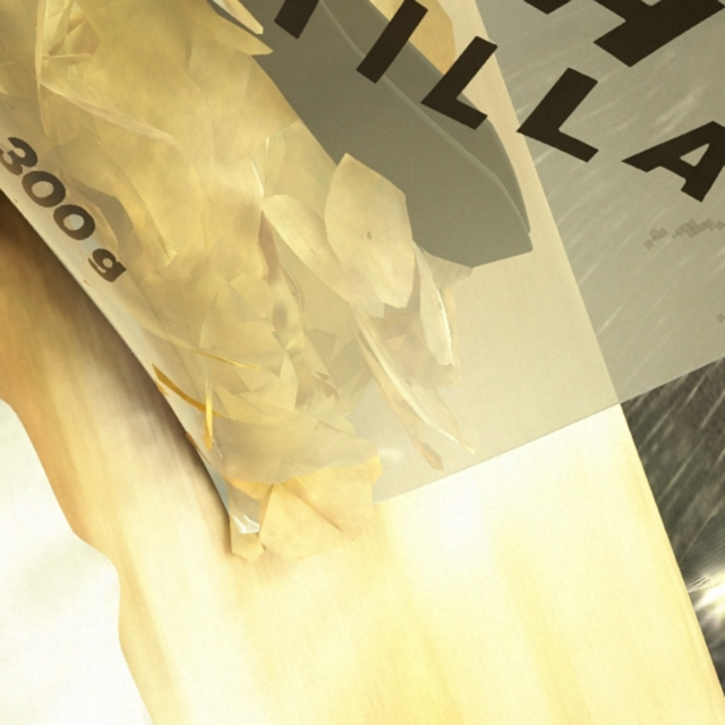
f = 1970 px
Query: Which is closer to the camera if you compare the tortilla chips at pixel 323,525 and point 616,650? Format: JSON
Result: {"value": "tortilla chips at pixel 323,525"}
Query: Find the depth of point 248,649. I need it in inches. A rough figure will do. Format: JSON
Result: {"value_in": 17}
Query: Depth of point 477,710 from the viewer, in inches? A rough figure will do. Format: JSON
Result: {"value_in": 21}
Query: Find the distance between point 363,724 and the camera. I need it in inches. A rough figure will do. Format: JSON
Result: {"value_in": 19}
Query: Tell me the distance from the viewpoint to point 569,526. I need it in inches. A rough figure will do. Format: JSON
Result: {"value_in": 24}
Query: Depth estimate for point 221,556, please. I need it in inches. A rough figure will do. Format: JSON
Result: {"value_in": 18}
